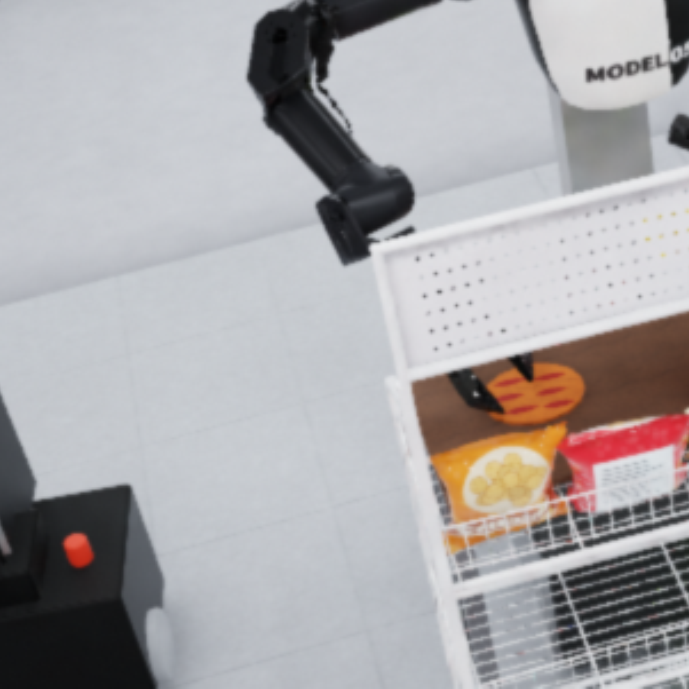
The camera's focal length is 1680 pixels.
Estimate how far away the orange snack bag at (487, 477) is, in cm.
209.2
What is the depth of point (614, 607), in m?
3.04
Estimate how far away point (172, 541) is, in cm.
364.0
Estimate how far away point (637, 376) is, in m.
2.41
